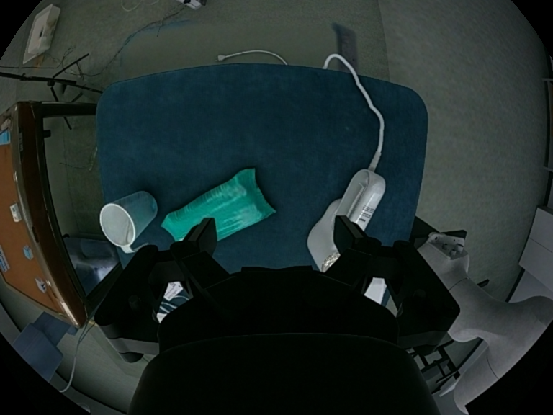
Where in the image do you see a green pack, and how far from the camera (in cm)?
(235, 208), 34.8 cm

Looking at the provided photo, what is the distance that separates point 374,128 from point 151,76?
0.420 meters

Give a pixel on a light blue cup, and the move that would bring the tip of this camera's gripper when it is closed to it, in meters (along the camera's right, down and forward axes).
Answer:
(137, 215), offset (-0.223, 0.000, 0.141)

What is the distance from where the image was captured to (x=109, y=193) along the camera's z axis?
366 mm

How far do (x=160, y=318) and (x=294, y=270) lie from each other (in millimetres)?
589

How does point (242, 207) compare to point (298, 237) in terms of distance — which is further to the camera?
point (298, 237)

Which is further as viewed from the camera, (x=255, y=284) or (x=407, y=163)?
(x=407, y=163)

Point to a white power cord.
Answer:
(337, 55)

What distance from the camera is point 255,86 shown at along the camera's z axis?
0.319 meters

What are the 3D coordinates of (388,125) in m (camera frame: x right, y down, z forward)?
(0.209, -0.154, 0.345)

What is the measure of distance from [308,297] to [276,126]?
0.326m

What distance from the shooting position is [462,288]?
28.2 centimetres

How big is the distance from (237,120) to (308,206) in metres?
0.197

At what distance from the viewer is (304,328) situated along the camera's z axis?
0.193 ft

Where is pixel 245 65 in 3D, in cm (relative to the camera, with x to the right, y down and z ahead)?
(-5.2, -23.8, 30.4)

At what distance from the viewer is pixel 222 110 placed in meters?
0.330

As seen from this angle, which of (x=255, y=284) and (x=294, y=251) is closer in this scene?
(x=255, y=284)

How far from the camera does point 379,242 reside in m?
0.105

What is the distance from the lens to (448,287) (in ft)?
1.009

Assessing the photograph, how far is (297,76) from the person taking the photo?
315 mm
